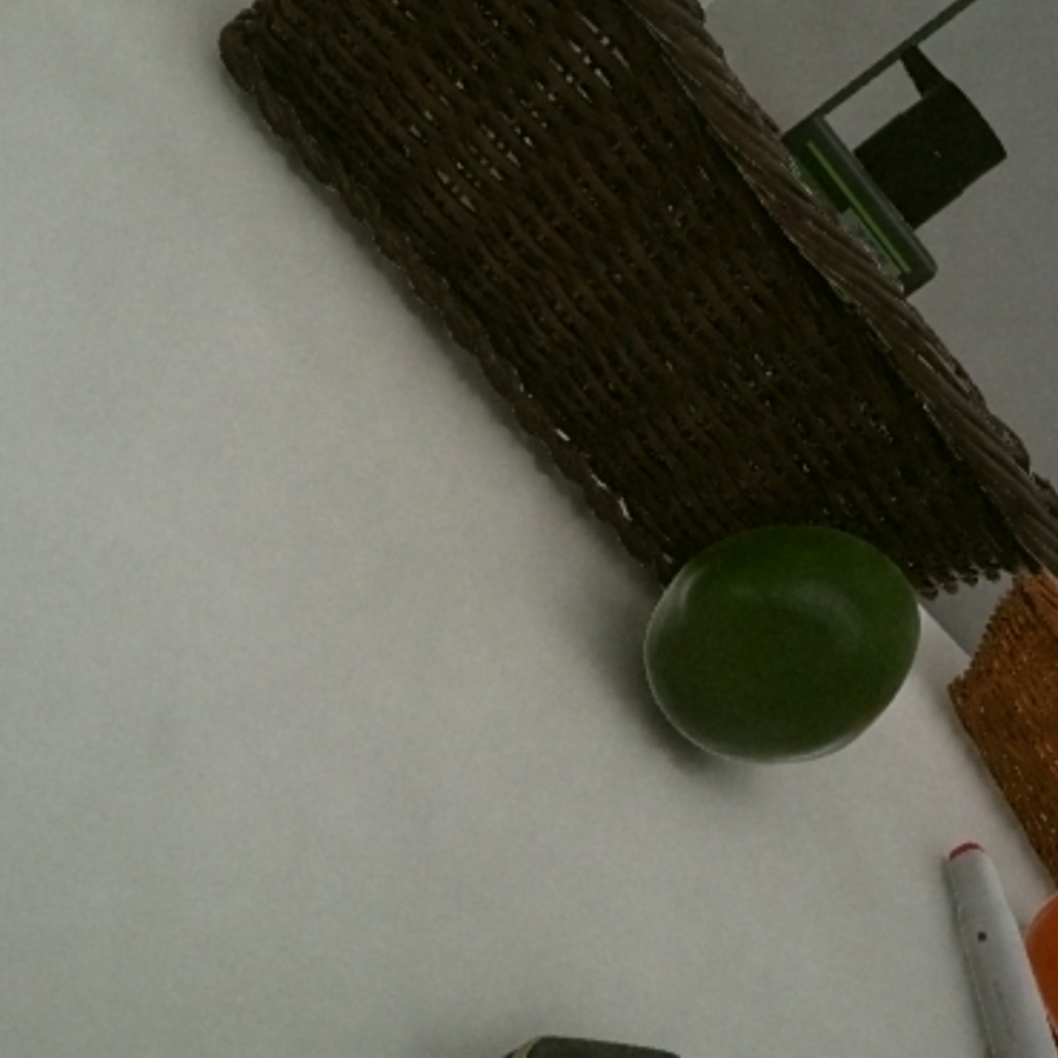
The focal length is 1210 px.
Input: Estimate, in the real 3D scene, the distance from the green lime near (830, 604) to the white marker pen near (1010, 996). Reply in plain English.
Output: A string stretched from the green lime near (830, 604) to the white marker pen near (1010, 996) would measure 6.7 inches.
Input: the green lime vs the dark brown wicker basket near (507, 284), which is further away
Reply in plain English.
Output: Comparing the dark brown wicker basket near (507, 284) and the green lime, the more distant object is the dark brown wicker basket.
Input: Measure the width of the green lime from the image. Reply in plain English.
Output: The physical width of the green lime comes out to 2.6 inches.
